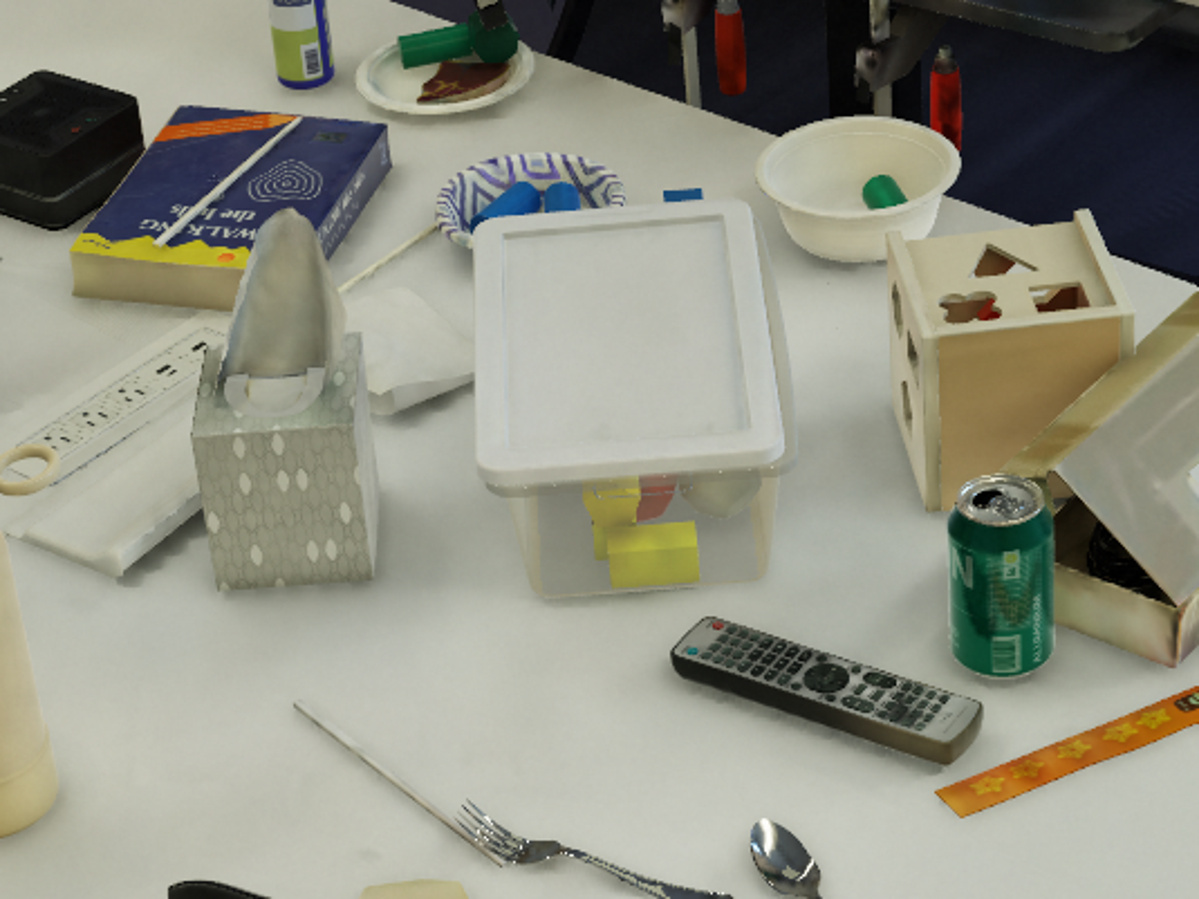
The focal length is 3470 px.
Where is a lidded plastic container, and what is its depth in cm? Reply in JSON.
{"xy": [565, 350], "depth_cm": 234.9}
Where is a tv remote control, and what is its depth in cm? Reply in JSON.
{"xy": [852, 707], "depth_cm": 214.2}
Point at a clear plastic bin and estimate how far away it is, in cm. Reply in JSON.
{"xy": [738, 521], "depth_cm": 226.2}
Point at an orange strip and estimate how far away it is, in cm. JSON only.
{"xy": [1182, 707], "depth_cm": 213.6}
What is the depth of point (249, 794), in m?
2.175
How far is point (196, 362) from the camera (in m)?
2.618
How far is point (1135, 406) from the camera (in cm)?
222.3
